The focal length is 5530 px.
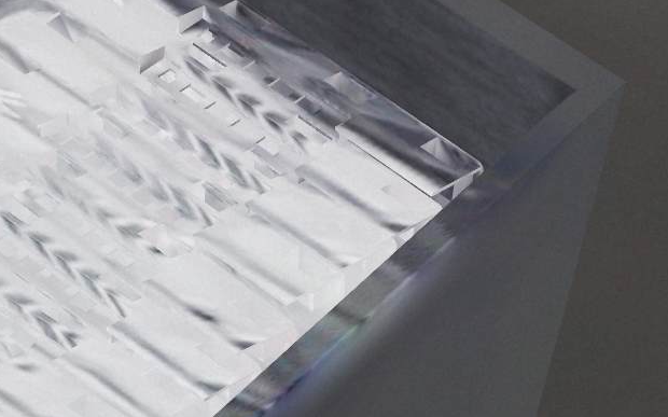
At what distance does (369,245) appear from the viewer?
103.73 inches

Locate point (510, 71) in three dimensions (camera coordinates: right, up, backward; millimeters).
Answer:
(84, 65, -2626)

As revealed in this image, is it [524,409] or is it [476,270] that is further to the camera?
[524,409]

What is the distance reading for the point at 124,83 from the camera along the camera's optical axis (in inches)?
104.98

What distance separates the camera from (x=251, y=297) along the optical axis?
8.501ft

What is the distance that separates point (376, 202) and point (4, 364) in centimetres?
20.4

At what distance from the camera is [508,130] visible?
8.715ft

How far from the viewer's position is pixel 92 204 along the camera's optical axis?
261.2cm

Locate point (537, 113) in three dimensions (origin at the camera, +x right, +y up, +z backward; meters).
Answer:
(0.097, 0.045, -2.632)

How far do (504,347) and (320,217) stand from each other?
13.1 cm

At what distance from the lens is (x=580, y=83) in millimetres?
2605

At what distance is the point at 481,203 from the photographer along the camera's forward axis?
2555 mm

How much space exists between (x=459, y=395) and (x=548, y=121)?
0.538 feet

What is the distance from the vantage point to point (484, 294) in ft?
8.598

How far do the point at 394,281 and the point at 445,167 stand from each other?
0.137 m

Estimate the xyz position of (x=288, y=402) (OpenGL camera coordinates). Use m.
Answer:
(-0.021, -0.087, -2.488)

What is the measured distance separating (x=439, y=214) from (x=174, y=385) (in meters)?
0.147

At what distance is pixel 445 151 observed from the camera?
266.8 cm

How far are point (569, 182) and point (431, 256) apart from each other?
0.396 ft
